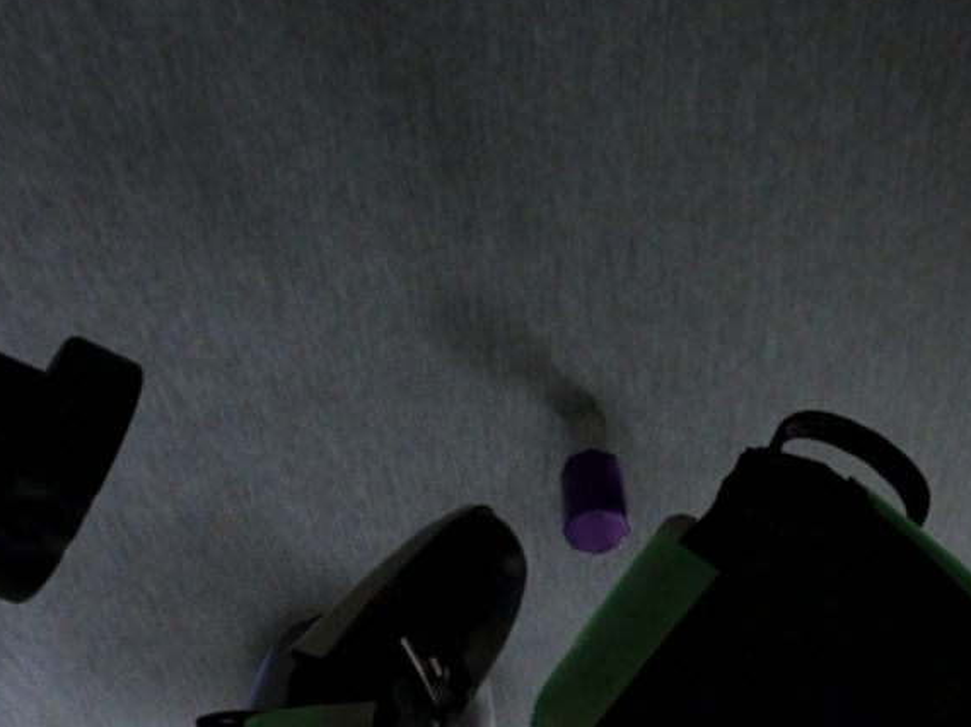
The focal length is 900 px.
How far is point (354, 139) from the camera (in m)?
0.20
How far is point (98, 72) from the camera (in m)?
0.19
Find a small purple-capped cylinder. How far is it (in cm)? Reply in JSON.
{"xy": [599, 512], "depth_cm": 20.8}
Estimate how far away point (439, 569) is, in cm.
16.7
